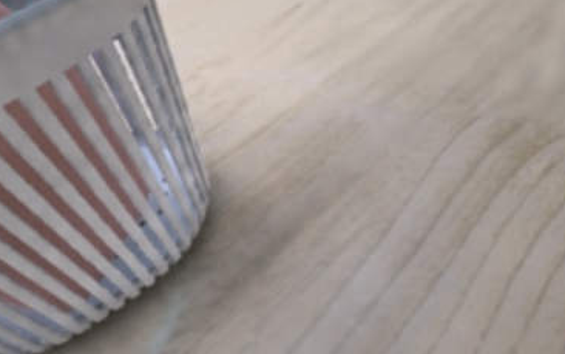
[request] Need the closer of the spot at x=201, y=124 and the spot at x=417, y=195 to the camera.
1) the spot at x=201, y=124
2) the spot at x=417, y=195
[reply] 2
[request] Check if the spot at x=550, y=223 is closer to camera than the spot at x=519, y=5.
1) No
2) Yes
[reply] 2
[request] nearer the camera? the spot at x=219, y=30 or the spot at x=198, y=269
1) the spot at x=198, y=269
2) the spot at x=219, y=30
[reply] 1
[request] The spot at x=178, y=102 is how far from the camera?
1) 18 in
2) 9 in
3) 5 in
[reply] 3
[request] Measure the straight-line distance from the spot at x=219, y=30 to the spot at x=550, y=223.
1) 9 in
2) 4 in
[reply] 1
[request] What distance separates the spot at x=201, y=124 from the spot at x=417, y=195?
1) 2 in
2) 4 in
[reply] 2
